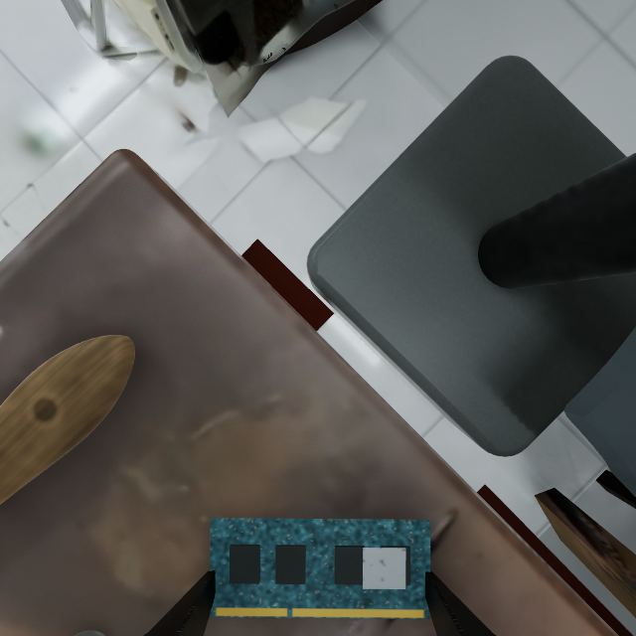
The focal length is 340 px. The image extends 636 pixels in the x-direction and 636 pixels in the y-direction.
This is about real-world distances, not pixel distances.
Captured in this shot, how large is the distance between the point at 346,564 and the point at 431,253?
61.3cm

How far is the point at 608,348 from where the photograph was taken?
25.48 inches

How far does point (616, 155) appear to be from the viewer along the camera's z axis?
643mm

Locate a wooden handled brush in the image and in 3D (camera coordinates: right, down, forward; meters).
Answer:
(81,386), at (-0.066, 0.019, 0.097)

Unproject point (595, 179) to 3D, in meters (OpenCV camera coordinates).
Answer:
(0.312, -0.156, 0.387)

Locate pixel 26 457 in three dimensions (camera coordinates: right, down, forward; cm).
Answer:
(-8.2, 3.9, 9.7)

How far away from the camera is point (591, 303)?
2.121 ft

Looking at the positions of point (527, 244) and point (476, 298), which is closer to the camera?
point (527, 244)

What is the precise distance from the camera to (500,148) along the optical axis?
25.37 inches

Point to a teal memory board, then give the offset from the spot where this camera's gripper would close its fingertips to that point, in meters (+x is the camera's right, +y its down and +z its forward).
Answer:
(260, 563), offset (-0.018, -0.006, -0.004)

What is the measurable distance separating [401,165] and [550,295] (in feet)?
1.22

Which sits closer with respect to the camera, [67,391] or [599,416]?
[67,391]

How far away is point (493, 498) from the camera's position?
84.9 centimetres

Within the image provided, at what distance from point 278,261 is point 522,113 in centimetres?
74.3

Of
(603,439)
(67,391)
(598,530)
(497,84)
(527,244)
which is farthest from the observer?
(598,530)

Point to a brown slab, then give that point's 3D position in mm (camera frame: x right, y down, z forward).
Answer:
[604, 555], at (570, 472, 685)

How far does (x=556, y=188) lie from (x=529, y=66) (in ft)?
0.77

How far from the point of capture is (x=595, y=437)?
41.9 centimetres

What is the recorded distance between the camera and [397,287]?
0.65 meters

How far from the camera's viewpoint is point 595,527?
0.75 m
